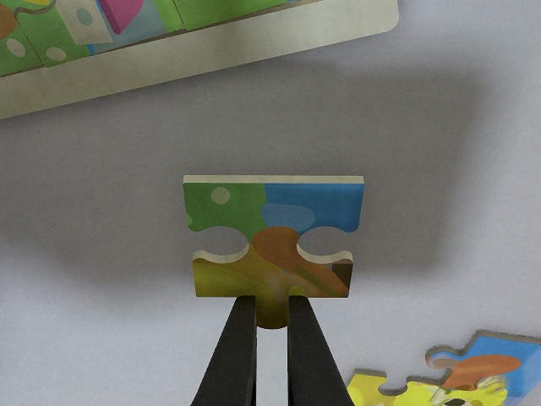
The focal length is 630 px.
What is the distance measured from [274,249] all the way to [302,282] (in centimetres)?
1.0

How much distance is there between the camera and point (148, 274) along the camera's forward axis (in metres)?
0.173

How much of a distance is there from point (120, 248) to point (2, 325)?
5.3 centimetres

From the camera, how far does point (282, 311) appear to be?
12.5cm

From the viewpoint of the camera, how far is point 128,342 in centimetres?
19.5

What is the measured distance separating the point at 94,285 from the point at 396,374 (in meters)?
0.100

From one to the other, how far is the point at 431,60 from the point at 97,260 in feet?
0.326

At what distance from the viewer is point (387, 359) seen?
20.0 cm

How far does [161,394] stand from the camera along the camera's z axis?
0.706ft

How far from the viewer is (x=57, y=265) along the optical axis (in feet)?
0.560

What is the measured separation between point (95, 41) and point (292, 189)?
49mm

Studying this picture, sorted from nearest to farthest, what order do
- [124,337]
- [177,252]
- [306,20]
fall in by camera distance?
[306,20] → [177,252] → [124,337]

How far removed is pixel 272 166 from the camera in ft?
0.481

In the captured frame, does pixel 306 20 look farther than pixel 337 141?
No

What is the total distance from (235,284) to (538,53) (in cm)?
7.6

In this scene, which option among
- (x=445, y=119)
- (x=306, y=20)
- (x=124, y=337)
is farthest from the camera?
(x=124, y=337)

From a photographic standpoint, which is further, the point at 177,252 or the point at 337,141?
the point at 177,252

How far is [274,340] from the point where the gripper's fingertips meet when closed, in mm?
68

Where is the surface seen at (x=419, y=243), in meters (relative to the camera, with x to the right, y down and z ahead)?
(0.039, 0.010, 0.164)

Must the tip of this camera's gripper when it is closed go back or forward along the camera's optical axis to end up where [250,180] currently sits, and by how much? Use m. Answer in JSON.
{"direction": "back", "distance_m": 0.027}

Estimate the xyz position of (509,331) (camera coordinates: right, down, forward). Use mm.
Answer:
(72, 39, 190)

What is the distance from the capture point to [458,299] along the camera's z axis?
0.179m

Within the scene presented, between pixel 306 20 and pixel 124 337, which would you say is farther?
pixel 124 337

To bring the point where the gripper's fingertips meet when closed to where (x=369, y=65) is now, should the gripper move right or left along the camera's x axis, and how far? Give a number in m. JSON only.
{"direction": "right", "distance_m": 0.020}

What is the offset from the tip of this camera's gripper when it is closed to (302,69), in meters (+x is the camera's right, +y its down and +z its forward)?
(0.006, -0.049, 0.001)

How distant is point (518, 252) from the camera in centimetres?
16.6

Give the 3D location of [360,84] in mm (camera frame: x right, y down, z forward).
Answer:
(19, -25, 132)
